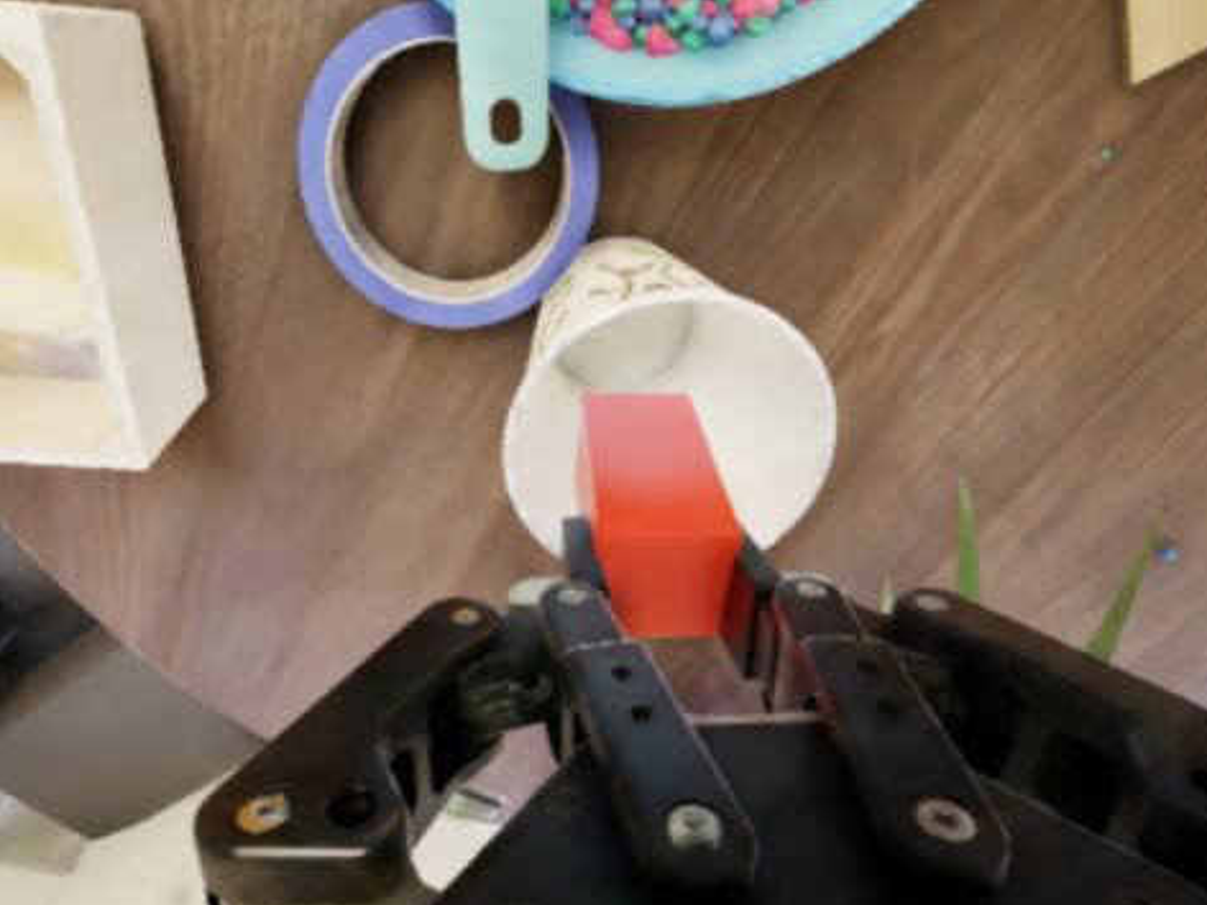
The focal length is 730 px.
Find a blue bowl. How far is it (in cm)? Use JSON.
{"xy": [827, 16], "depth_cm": 18.9}
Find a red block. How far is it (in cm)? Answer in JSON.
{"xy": [666, 530], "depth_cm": 14.4}
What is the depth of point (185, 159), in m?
0.253
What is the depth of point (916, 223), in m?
0.271
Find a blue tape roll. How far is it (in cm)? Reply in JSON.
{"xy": [579, 200], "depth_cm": 24.1}
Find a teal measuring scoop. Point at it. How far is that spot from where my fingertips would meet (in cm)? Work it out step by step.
Where the fingertips would meet: at (645, 552), depth ≈ 17.4 cm
Teal measuring scoop: at (494, 52), depth ≈ 17.7 cm
Forward = object depth − fingertip depth = 17.7 − 17.4 = 0.3 cm
Right of the fingertips ≈ -3.6 cm
Down from the fingertips ≈ -12.1 cm
Distance = √(forward² + right² + down²) = √(0.3² + (-3.6)² + (-12.1)²) = 12.6 cm
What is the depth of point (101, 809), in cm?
118.3
